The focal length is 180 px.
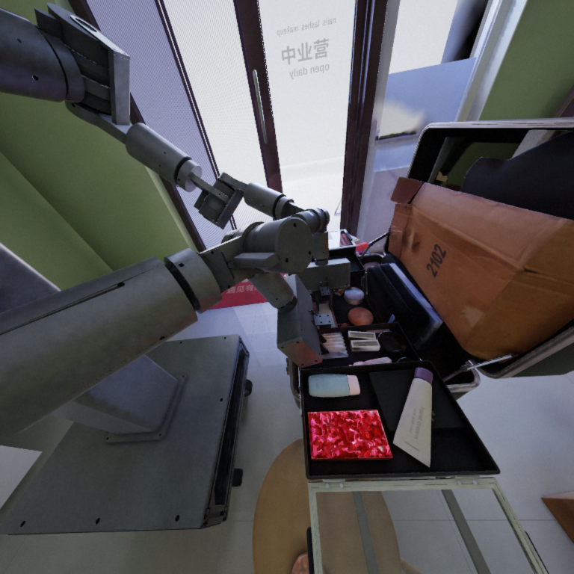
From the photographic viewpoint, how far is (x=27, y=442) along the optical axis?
967 mm

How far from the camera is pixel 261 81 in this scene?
111.2 centimetres

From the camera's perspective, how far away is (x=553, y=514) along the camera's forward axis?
59.5cm

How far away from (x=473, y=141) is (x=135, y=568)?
1707mm

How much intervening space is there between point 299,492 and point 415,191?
856 millimetres

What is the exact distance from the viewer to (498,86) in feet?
3.40

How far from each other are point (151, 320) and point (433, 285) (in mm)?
599

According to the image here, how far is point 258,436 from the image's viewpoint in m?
0.85

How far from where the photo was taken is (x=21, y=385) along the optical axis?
0.313 ft

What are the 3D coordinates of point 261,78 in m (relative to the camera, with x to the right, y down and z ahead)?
(-0.157, -1.267, 1.104)

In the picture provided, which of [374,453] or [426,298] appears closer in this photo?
[374,453]

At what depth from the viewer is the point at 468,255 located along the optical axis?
0.36 metres

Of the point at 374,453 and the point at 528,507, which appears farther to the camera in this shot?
the point at 528,507

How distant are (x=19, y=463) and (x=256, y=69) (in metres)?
2.33

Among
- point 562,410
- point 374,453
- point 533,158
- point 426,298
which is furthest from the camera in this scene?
point 562,410

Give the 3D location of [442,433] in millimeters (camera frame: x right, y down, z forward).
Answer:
(255, 240, 298)

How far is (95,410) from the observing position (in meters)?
0.41
